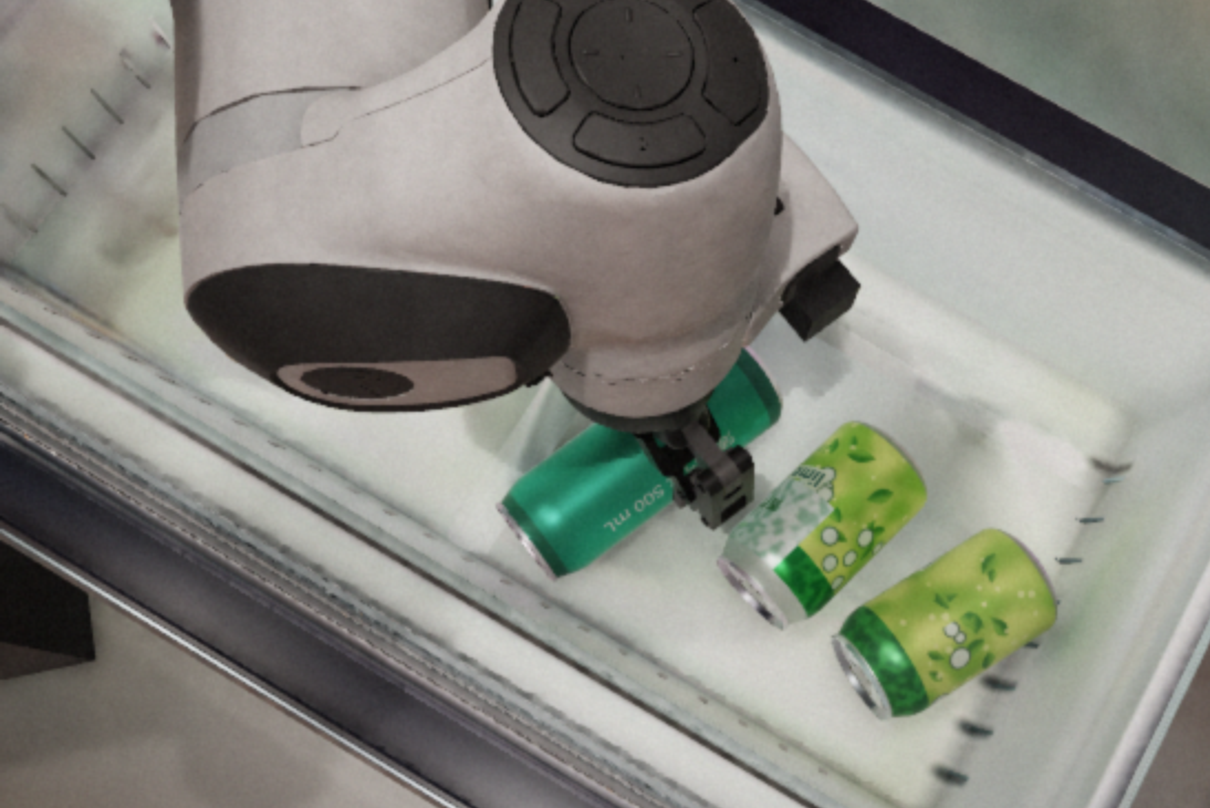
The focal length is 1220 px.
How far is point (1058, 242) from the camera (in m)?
0.66
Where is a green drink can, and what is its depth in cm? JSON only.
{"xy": [823, 499], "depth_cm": 65.4}
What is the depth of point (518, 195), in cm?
30.8
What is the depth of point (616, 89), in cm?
30.1
